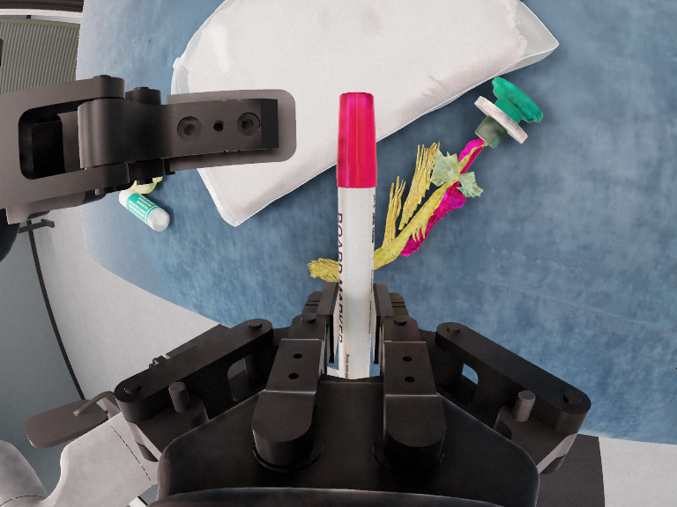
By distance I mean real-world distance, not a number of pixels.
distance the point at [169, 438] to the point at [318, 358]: 0.045 metres
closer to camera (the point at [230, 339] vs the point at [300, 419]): the point at [300, 419]
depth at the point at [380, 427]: 0.069 metres
